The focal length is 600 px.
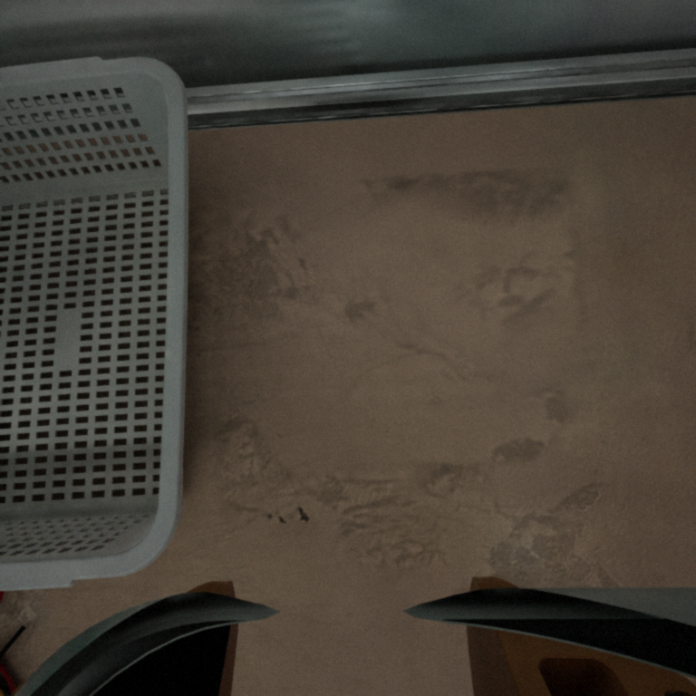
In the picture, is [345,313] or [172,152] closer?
[172,152]

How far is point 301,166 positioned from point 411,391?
0.215 meters

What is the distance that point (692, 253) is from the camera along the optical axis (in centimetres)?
46.0

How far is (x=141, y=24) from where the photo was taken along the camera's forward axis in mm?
553

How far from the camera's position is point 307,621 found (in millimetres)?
425

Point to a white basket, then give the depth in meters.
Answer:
(155,114), 0.456 meters

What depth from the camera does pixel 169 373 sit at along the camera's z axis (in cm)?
36.6

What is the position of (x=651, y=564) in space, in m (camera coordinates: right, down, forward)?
(0.207, 0.148, 0.411)

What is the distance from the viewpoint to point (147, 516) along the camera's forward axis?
43.6 centimetres

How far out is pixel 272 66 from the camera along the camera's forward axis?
605 millimetres

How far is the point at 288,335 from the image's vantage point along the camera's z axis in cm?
47.7

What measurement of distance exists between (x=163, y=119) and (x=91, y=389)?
21.6 centimetres

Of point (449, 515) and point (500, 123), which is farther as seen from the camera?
point (500, 123)

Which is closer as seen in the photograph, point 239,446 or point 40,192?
point 239,446

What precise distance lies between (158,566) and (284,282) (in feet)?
0.777

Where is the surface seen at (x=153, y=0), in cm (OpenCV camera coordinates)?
(-17.0, -30.4, 52.5)

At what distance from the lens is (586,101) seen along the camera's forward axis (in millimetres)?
548

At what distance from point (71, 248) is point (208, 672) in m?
0.551
